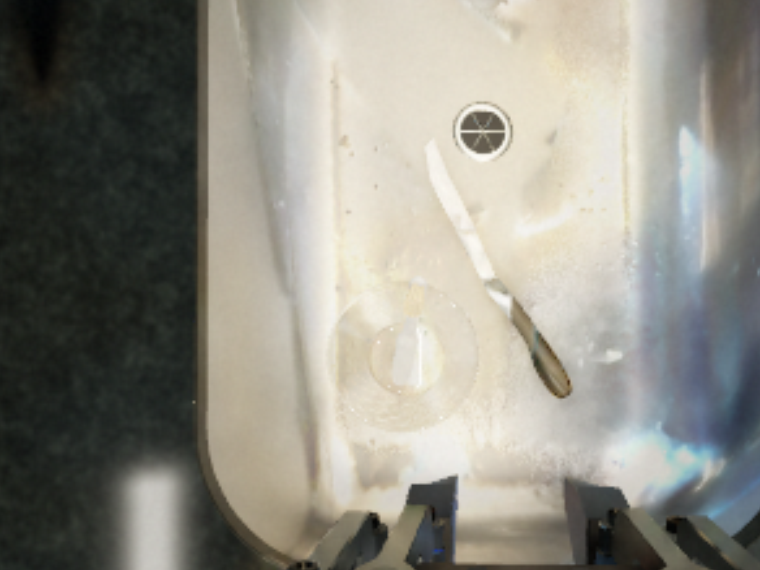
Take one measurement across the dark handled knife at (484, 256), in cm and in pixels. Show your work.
True size ≈ 20.5 cm
Edges: (427, 157), (565, 398)
Size in the image = √((565 − 427)² + (398 − 157)²) = 278 px
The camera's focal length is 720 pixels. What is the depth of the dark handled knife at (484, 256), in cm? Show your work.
Depth = focal length × true size ÷ size in the image = 720 × 20.5 ÷ 278 = 53.1 cm
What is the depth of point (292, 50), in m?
0.516
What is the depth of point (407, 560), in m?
0.128
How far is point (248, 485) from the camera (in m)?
0.435
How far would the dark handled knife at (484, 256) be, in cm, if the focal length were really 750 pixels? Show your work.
Depth = focal length × true size ÷ size in the image = 750 × 20.5 ÷ 278 = 55.3 cm
